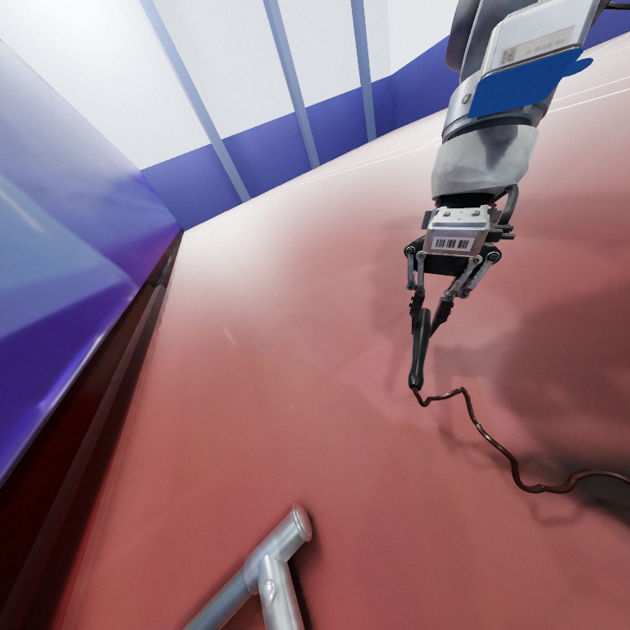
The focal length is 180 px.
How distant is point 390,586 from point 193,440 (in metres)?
0.345

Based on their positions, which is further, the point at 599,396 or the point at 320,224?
the point at 320,224

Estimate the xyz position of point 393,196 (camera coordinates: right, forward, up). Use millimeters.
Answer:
(440, 1021, 665)

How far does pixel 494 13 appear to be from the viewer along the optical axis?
0.133m

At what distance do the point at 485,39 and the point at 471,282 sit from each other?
0.193 meters

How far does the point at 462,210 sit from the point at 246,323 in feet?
1.813

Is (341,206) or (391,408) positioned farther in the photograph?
(341,206)

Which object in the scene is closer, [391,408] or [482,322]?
[391,408]

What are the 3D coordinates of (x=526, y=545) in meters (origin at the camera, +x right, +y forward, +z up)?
(0.184, 0.159, -0.201)

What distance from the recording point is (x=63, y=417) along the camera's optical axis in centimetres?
38.3

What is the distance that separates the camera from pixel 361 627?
0.157 m

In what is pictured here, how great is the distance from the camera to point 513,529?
0.166 m

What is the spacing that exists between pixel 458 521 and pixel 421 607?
72 millimetres

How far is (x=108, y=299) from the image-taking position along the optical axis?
0.606 meters

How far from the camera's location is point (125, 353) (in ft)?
2.019

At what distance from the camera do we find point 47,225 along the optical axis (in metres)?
0.576

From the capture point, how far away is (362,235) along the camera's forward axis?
772 mm
